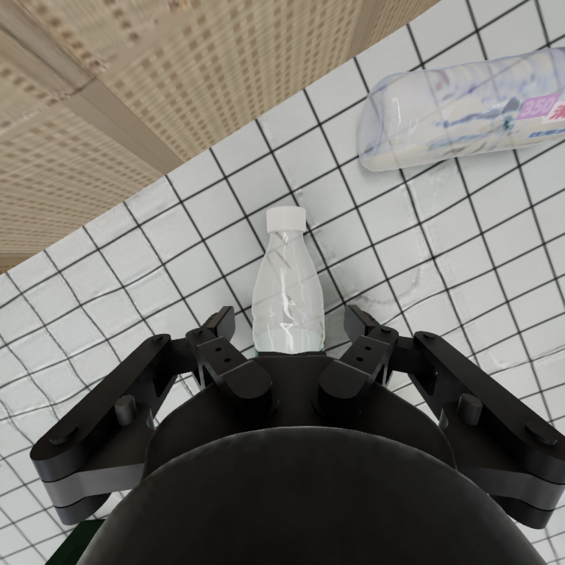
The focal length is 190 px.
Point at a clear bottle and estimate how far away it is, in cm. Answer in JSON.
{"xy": [282, 312], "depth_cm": 13.3}
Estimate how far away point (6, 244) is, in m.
0.530
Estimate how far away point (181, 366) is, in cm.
9.9
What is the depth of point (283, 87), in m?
0.442
